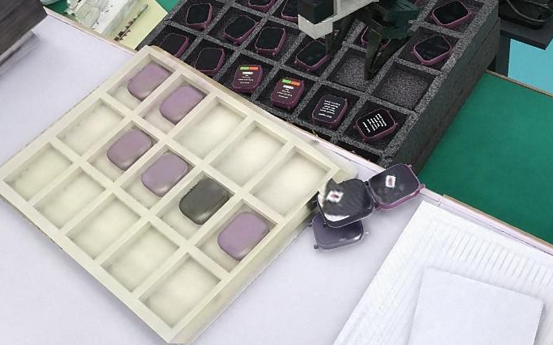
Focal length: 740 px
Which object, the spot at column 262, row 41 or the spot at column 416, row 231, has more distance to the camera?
The spot at column 262, row 41.
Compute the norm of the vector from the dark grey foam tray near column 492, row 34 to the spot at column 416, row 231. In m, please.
0.479 m.
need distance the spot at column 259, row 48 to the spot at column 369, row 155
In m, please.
0.246 m.
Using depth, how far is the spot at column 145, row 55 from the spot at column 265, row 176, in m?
0.234 m.
